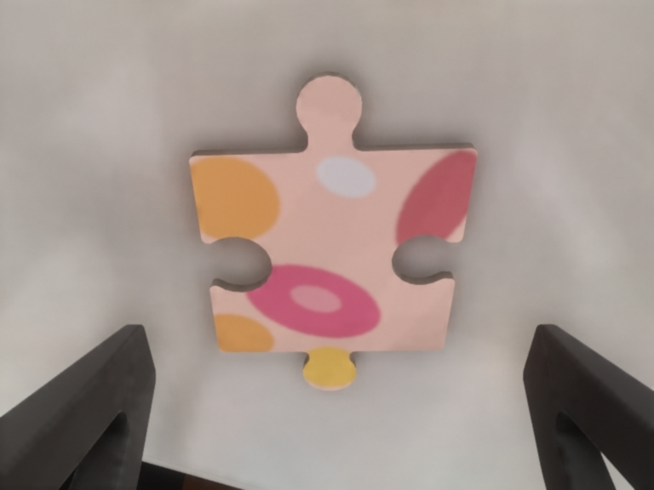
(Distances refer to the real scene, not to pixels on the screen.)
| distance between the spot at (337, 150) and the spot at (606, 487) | 6.7 cm |
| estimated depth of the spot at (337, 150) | 8.8 cm |
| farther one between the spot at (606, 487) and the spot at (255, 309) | the spot at (255, 309) |
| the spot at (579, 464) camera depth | 8.6 cm |
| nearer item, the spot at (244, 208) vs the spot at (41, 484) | the spot at (41, 484) |
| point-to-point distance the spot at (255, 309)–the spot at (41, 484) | 5.1 cm |
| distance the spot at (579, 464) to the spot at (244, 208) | 6.8 cm |
